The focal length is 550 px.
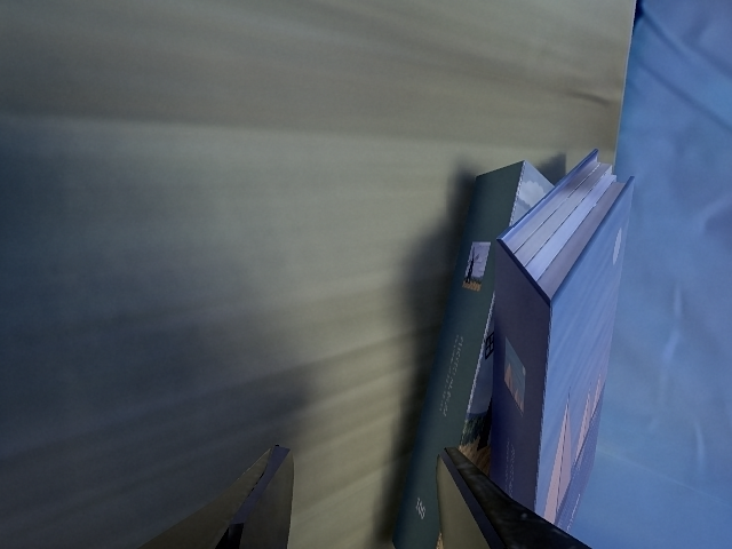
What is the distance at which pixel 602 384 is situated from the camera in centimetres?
28.6

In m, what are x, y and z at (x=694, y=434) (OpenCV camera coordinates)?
(0.223, 0.108, 0.374)

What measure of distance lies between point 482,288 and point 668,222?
0.224m

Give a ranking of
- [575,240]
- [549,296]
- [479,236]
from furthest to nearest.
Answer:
[479,236]
[575,240]
[549,296]

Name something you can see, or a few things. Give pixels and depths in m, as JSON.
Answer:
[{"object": "purple blue photo album", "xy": [579, 247], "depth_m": 0.190}]

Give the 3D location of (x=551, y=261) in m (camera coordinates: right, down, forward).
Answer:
(0.061, -0.004, 0.182)

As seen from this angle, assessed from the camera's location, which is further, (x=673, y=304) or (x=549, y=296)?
(x=673, y=304)

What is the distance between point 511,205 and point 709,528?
1.045ft

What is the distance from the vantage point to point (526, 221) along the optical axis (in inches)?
8.39

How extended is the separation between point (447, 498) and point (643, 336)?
1.052ft

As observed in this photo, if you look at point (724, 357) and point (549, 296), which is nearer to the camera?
point (549, 296)

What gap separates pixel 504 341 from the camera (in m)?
0.197

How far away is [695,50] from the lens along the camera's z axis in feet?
1.131

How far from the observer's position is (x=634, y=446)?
40.3 centimetres

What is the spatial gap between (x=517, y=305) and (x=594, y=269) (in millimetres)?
39

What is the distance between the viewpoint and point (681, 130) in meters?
0.358

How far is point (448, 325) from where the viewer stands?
244 millimetres

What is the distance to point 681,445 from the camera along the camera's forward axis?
38.1 centimetres
